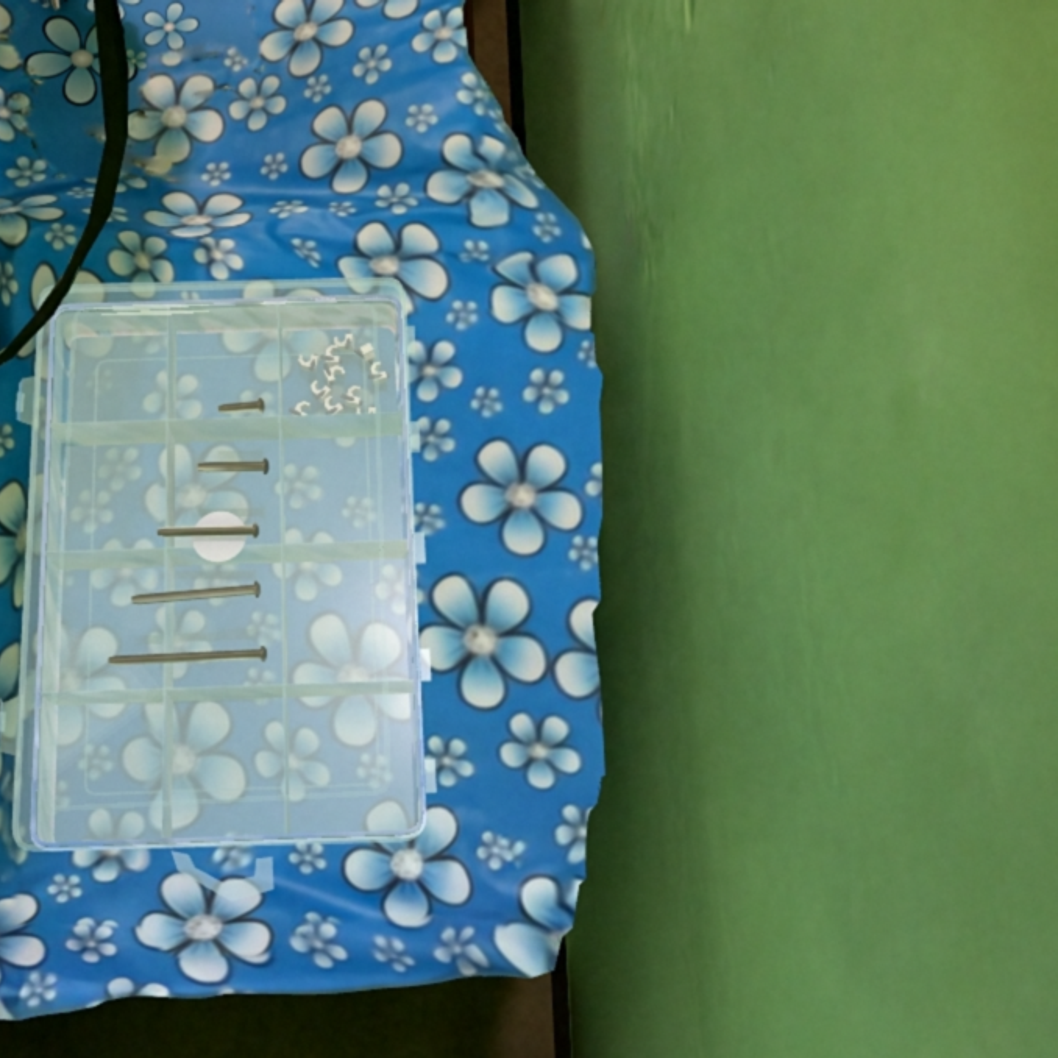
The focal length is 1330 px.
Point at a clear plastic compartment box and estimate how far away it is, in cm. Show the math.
Location: (308, 706)
Edge pixels: (204, 281), (219, 847)
Span in pixels = √((219 − 204)² + (847 − 281)²) = 566 px
Real span ≈ 29.3 cm
Depth = focal length × real span ÷ span in pixels = 1330 × 29.3 ÷ 566 = 68.8 cm
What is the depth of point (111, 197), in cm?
48.5
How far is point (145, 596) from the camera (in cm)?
64.5
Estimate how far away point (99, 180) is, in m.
0.480
